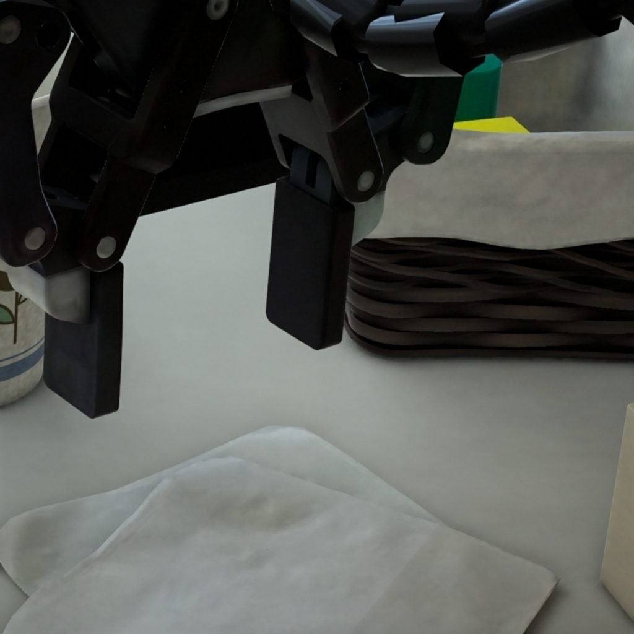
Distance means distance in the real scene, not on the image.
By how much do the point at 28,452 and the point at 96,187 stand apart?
267mm

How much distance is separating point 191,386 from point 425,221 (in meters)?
0.097

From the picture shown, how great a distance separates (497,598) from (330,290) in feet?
0.555

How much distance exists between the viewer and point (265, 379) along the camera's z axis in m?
0.805

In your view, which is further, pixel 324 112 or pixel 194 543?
pixel 194 543

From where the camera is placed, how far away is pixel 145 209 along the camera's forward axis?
148.4cm

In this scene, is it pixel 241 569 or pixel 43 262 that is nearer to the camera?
pixel 43 262

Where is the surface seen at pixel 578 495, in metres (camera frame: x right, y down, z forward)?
(0.084, 0.057, 0.752)

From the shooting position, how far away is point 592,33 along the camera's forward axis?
0.315 m

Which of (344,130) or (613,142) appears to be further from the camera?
(613,142)

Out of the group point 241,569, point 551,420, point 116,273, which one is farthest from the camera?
point 551,420

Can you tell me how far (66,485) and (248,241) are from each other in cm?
18.9

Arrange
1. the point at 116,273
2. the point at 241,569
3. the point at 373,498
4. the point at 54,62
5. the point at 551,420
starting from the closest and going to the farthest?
the point at 54,62, the point at 116,273, the point at 241,569, the point at 373,498, the point at 551,420

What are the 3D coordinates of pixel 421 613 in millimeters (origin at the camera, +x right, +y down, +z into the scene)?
(30, 86, 680)

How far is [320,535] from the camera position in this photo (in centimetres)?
71.1

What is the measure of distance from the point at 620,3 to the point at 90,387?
0.237m

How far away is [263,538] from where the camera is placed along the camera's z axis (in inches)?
27.86

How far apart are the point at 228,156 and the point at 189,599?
0.895 metres

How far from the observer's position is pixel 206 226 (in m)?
0.908

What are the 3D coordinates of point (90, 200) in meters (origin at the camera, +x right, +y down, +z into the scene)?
(-0.048, -0.025, 0.500)

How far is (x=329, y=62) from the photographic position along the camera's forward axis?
0.518 metres

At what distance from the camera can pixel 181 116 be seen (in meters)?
0.497

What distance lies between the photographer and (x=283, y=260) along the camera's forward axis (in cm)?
56.6
